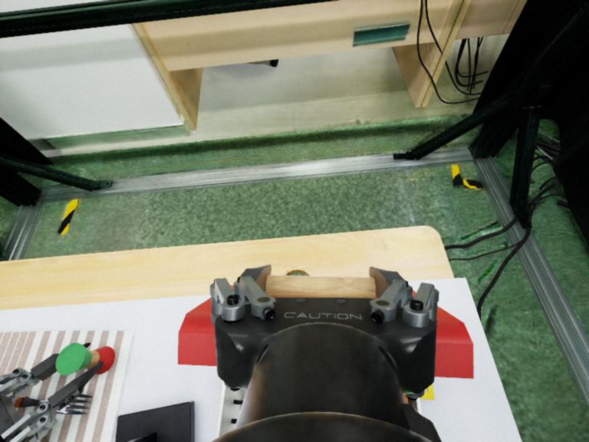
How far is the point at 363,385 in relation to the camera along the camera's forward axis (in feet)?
0.216

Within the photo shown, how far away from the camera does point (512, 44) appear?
0.924 metres

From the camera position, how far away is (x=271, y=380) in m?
0.072

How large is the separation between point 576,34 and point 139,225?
1.611 m

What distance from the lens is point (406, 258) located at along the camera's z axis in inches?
18.01

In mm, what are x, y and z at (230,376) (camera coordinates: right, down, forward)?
(-26, 63, 114)

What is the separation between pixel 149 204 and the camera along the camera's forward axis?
4.221 feet

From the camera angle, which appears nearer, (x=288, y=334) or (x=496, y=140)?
(x=288, y=334)

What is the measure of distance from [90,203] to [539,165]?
2.016 m

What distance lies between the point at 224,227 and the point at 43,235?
0.808 meters

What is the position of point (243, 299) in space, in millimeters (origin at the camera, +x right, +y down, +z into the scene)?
(-27, 42, 152)

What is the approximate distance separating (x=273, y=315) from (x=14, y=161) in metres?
1.513

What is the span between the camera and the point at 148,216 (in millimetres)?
1257

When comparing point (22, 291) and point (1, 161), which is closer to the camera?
point (22, 291)

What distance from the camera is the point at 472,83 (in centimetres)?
137.9

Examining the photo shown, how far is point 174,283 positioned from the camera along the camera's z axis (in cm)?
46.4

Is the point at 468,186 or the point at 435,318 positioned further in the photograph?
the point at 468,186
